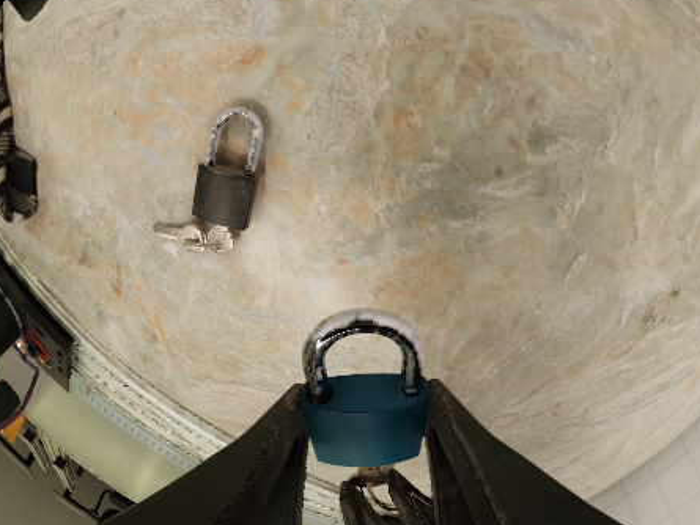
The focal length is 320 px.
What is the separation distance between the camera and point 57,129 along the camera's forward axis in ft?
0.462

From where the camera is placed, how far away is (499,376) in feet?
0.641

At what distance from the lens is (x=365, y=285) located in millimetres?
172

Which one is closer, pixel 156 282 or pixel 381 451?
pixel 381 451

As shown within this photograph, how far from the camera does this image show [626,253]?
14.9 centimetres

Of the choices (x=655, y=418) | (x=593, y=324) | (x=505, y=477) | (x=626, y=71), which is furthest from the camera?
(x=655, y=418)

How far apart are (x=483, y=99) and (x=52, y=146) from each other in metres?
0.279

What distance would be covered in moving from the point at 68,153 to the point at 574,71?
1.022ft

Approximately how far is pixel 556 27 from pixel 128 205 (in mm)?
261

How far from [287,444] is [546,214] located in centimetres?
16.2

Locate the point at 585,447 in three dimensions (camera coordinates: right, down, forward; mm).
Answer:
(265, 207, 240)

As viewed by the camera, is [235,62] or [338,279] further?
[338,279]

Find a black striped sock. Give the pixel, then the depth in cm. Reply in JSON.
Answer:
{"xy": [25, 205], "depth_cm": 15.4}

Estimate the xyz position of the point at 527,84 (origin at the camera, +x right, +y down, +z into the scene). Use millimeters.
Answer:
(85, -89, 120)

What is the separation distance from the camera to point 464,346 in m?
0.186

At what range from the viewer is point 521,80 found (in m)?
0.119

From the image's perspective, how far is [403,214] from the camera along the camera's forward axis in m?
0.154

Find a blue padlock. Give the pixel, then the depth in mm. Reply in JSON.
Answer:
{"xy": [361, 436], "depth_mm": 82}

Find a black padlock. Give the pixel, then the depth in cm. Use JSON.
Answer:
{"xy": [227, 190], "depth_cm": 14.2}

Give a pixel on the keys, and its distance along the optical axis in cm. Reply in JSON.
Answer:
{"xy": [214, 236], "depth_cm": 15.8}

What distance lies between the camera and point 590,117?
4.73 inches
